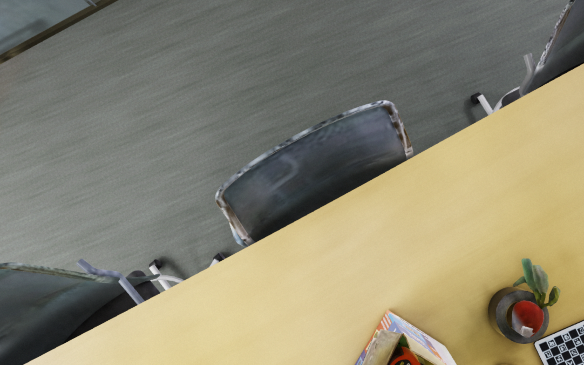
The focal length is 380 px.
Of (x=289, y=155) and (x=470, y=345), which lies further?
(x=470, y=345)

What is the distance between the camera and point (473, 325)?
37.67 inches

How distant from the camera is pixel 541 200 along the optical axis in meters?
0.961

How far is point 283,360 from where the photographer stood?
99.8 cm

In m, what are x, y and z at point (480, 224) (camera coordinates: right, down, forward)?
(0.490, 0.109, 0.972)

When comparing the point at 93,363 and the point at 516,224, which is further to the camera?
the point at 93,363

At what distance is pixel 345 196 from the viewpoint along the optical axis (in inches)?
39.82

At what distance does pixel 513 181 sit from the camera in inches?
38.25

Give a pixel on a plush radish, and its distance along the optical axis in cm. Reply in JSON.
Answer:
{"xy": [525, 324], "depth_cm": 86.3}

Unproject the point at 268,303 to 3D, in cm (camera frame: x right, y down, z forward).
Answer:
(-6.0, 31.6, 101.1)

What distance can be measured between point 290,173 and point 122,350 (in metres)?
0.651

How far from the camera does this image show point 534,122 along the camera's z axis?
3.204ft

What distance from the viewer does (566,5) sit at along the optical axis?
33.95 inches

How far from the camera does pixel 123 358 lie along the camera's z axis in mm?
1038

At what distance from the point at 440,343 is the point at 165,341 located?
70.6cm

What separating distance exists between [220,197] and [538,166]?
0.815 meters

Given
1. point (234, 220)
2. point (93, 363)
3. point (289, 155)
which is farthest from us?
point (93, 363)

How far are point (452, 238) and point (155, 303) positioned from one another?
0.799 m
